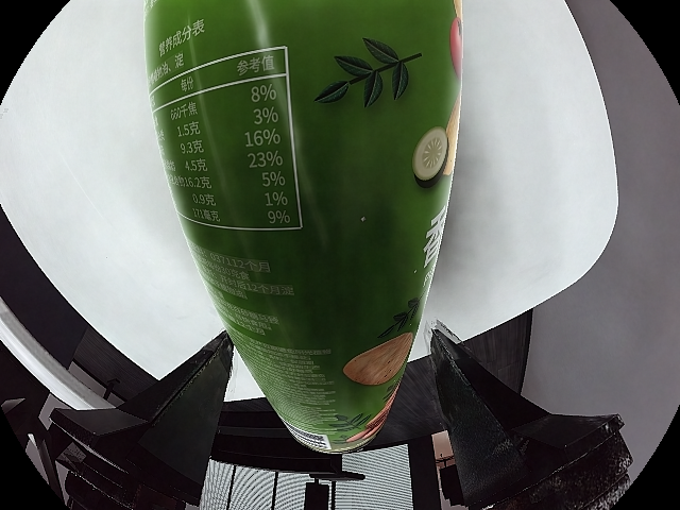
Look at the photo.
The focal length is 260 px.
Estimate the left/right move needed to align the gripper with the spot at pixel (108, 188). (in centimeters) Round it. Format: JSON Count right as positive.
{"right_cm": -12}
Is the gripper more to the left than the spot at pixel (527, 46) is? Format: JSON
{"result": true}
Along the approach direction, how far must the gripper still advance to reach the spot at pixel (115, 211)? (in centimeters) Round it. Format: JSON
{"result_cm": 3}
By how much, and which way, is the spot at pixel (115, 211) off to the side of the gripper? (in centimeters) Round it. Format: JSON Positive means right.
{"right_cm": -12}
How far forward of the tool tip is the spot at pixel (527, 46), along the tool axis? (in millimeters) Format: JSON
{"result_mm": 14}
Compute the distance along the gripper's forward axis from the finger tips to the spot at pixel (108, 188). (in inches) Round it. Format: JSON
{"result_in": 1}
